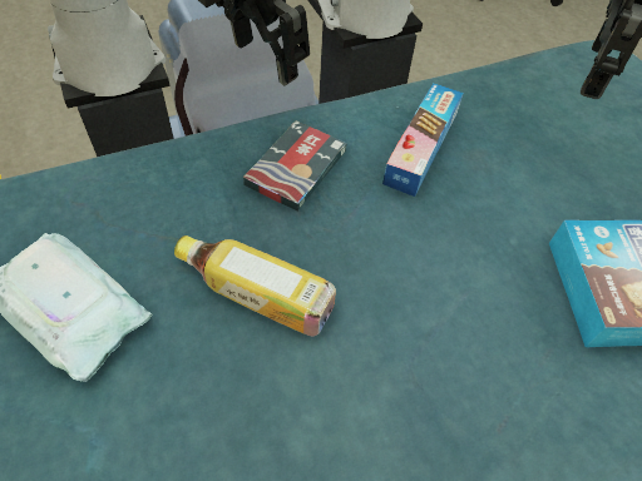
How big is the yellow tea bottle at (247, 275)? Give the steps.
Real size: about 19.3 cm
Endpoints: (189, 249), (329, 313)
Size in pixels = sqrt((329 - 189)^2 + (313 - 249)^2) = 154 px
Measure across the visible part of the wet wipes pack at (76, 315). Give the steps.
Real size: about 15.9 cm
Endpoints: (16, 256), (113, 350)
Size in pixels = sqrt((113 - 16)^2 + (350 - 256)^2) = 135 px
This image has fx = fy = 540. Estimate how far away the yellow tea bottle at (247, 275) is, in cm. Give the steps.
Depth = focal length * real size / size in pixels = 540 * 19.3 / 154 = 67.7 cm
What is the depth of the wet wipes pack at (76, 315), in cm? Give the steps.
Depth = focal length * real size / size in pixels = 540 * 15.9 / 135 = 63.6 cm
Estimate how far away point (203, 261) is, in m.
0.657
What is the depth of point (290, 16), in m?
0.509
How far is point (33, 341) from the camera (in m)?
0.595
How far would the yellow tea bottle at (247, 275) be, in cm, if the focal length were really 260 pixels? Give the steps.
Depth = focal length * real size / size in pixels = 260 * 19.3 / 154 = 32.6 cm
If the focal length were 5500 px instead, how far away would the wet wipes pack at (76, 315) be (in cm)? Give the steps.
Depth = focal length * real size / size in pixels = 5500 * 15.9 / 135 = 647.8 cm
